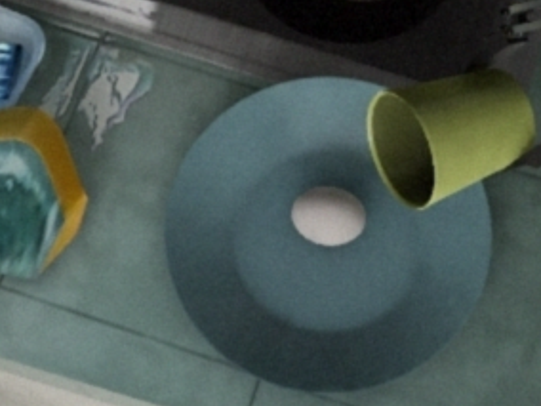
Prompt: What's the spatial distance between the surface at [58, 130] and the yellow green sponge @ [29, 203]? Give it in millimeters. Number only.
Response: 55

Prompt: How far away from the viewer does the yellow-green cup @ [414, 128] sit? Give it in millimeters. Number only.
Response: 837

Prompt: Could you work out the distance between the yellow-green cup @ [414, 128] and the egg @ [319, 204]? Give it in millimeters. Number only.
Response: 87

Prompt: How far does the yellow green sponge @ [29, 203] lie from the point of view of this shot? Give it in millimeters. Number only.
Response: 871

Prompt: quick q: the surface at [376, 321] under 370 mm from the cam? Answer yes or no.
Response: No.

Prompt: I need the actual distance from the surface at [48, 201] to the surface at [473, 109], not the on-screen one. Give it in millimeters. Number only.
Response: 307

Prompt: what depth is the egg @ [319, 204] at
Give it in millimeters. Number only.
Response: 861

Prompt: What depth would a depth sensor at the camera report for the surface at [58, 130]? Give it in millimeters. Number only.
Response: 873

